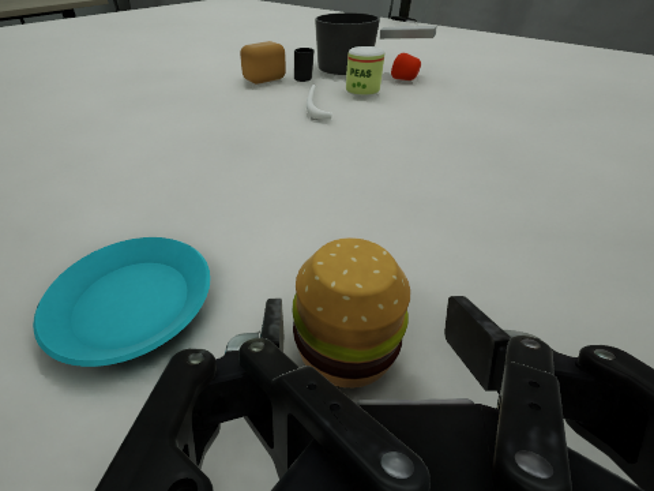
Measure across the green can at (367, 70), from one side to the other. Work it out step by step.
Real size: about 4.4 cm
Edge pixels: (347, 69), (382, 72)
Apparent size = sqrt((382 - 347)^2 + (72 - 69)^2) = 35 px
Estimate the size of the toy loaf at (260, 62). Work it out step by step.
Real size: about 6.5 cm
Edge pixels: (241, 66), (285, 58)
Apparent size = sqrt((285 - 241)^2 + (66 - 58)^2) = 45 px
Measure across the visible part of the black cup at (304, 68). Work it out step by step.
Real size: about 4.8 cm
Edge pixels: (304, 48), (304, 81)
Apparent size = 81 - 48 = 33 px
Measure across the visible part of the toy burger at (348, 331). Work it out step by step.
Real size: about 6.8 cm
Edge pixels: (345, 387), (355, 237)
Apparent size = sqrt((355 - 345)^2 + (387 - 237)^2) = 150 px
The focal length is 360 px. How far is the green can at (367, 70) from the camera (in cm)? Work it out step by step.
Depth = focal length * real size / apparent size = 360 * 4.4 / 35 = 45.3 cm
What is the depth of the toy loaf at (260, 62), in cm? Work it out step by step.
Depth = focal length * real size / apparent size = 360 * 6.5 / 45 = 52.0 cm
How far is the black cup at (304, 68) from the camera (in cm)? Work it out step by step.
Depth = focal length * real size / apparent size = 360 * 4.8 / 33 = 52.4 cm
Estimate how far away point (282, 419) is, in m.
0.09
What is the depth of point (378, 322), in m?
0.14
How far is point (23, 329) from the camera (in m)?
0.20
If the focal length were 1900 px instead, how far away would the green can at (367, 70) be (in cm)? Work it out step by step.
Depth = focal length * real size / apparent size = 1900 * 4.4 / 35 = 238.9 cm
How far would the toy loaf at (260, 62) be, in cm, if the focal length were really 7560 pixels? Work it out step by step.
Depth = focal length * real size / apparent size = 7560 * 6.5 / 45 = 1092.0 cm
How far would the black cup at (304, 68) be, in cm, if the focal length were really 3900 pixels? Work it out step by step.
Depth = focal length * real size / apparent size = 3900 * 4.8 / 33 = 567.3 cm
